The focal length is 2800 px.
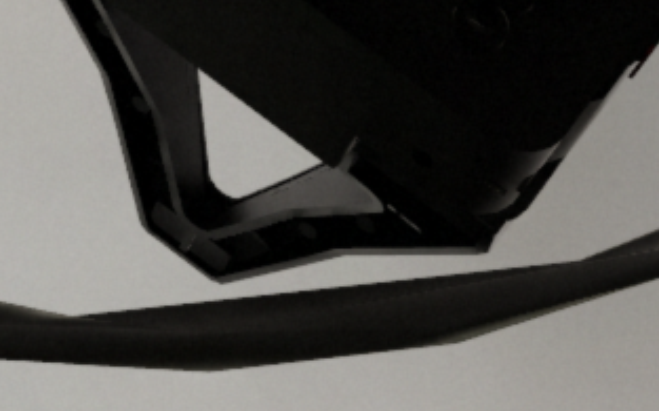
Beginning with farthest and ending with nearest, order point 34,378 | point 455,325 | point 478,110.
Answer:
1. point 34,378
2. point 478,110
3. point 455,325

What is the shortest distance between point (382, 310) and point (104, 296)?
1.565ft

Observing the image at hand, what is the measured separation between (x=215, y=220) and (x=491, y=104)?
9.7 cm

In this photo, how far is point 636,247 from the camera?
8.23 inches

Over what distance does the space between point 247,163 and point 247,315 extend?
485 millimetres

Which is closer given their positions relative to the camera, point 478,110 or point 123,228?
point 478,110

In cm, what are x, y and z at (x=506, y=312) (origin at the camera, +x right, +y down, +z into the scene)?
(1.3, 0.8, 20.9)

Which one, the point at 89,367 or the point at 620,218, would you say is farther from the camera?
the point at 89,367

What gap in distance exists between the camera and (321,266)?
67.5 cm

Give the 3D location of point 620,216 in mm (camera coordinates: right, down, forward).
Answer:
(65, 2, 622)

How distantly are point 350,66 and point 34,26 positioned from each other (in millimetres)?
448

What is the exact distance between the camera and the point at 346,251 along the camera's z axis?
1.124 feet

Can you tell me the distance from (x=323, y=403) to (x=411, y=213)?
339 millimetres

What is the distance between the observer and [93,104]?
709 mm

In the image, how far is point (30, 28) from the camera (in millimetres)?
716

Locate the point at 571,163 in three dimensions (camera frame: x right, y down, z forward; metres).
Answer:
(0.055, -0.010, 0.638)

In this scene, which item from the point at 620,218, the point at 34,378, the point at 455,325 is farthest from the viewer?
the point at 34,378

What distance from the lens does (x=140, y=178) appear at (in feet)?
1.199

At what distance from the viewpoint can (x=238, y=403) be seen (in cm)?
66.0

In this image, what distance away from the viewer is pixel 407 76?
0.273 metres

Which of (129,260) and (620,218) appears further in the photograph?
(129,260)

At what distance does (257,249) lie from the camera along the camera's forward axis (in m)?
0.366
